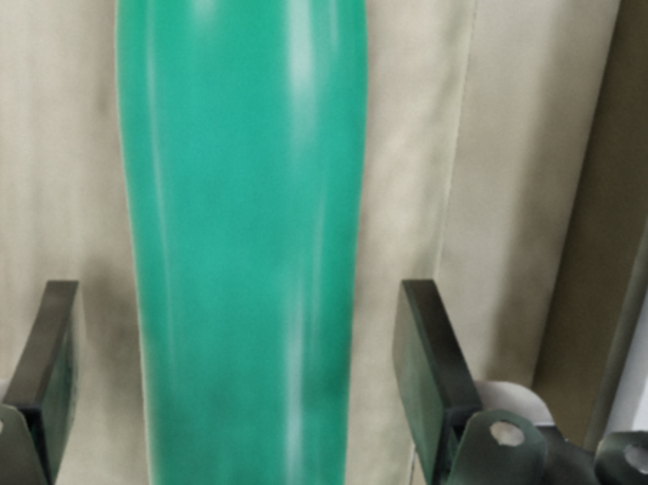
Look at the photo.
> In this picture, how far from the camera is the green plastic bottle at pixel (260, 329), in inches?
6
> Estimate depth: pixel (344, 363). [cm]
16
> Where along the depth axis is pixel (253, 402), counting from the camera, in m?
0.15
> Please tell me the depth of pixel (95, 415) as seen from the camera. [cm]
19
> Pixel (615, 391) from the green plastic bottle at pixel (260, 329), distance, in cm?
42
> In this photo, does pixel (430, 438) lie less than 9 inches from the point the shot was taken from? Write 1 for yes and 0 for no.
1
